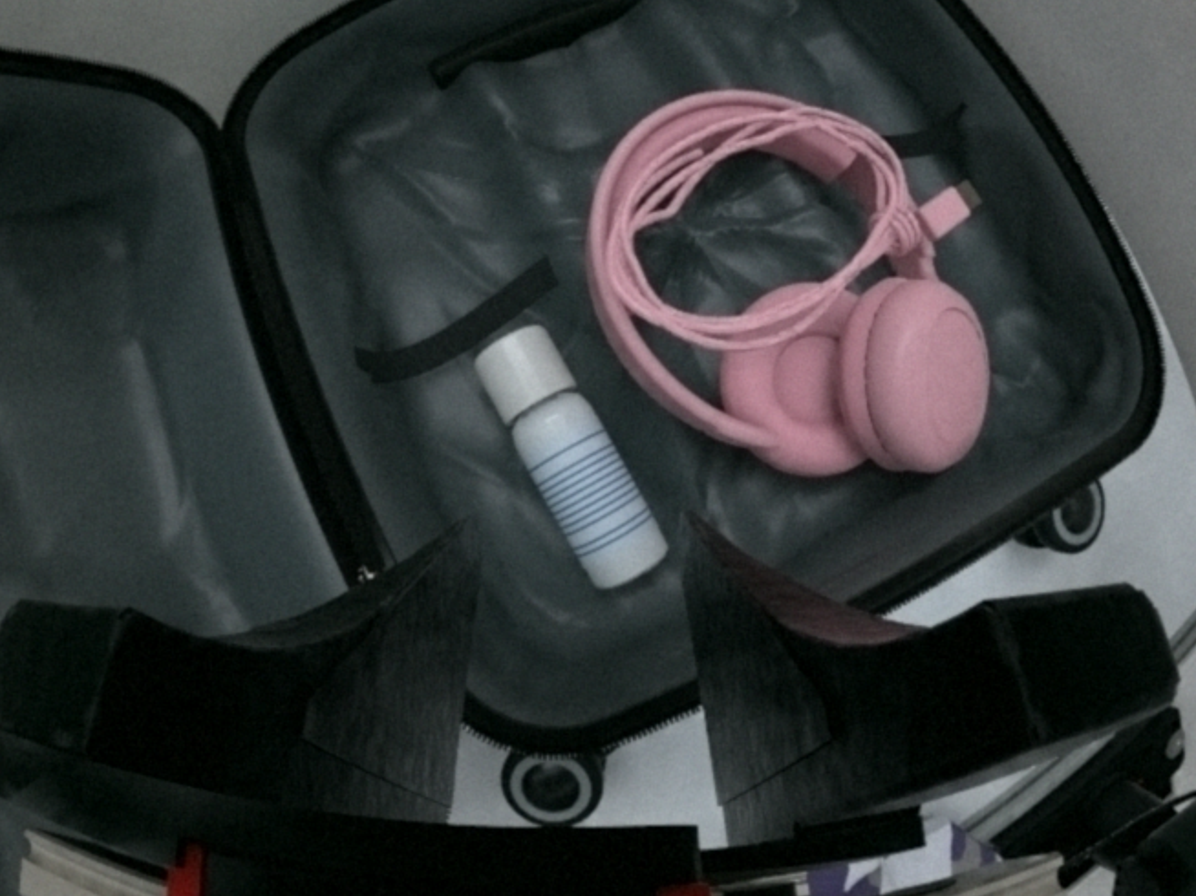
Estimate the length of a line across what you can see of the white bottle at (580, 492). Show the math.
Real size ≈ 4.0 cm
Endpoints: (550, 510), (625, 468)
Apparent size = √((625 - 550)² + (510 - 468)²) = 86 px
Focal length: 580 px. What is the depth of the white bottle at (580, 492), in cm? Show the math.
Distance from the camera = focal length · real size / apparent size = 580 · 4.0 / 86 = 27.0 cm
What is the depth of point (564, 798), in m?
0.275
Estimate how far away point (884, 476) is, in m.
0.293
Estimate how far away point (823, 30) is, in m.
0.281
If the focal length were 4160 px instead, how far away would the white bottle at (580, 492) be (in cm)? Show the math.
Distance from the camera = focal length · real size / apparent size = 4160 · 4.0 / 86 = 193.5 cm
